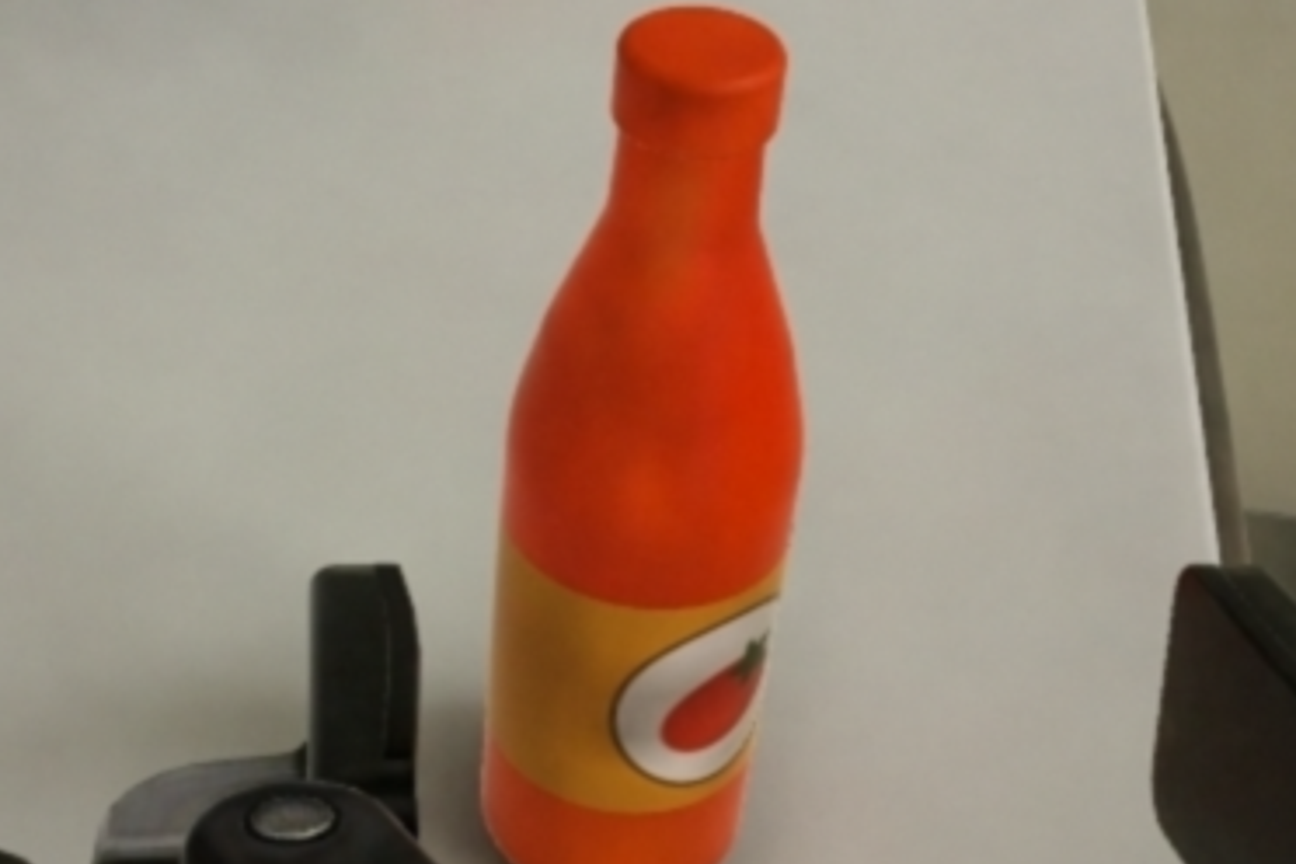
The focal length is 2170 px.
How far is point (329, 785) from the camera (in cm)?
12.1
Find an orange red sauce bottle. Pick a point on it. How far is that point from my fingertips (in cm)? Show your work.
Where the fingertips would meet: pixel (774, 656), depth ≈ 17.1 cm
Orange red sauce bottle: pixel (646, 367), depth ≈ 21.5 cm
Ahead = object depth - fingertip depth = 21.5 - 17.1 = 4.4 cm
Right of the fingertips ≈ -0.7 cm
Down from the fingertips ≈ -2.1 cm
Straight-line distance = sqrt(ahead^2 + right^2 + down^2) = sqrt(4.4^2 + (-0.7)^2 + (-2.1)^2) = 4.9 cm
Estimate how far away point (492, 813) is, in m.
0.261
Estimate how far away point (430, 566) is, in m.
0.305
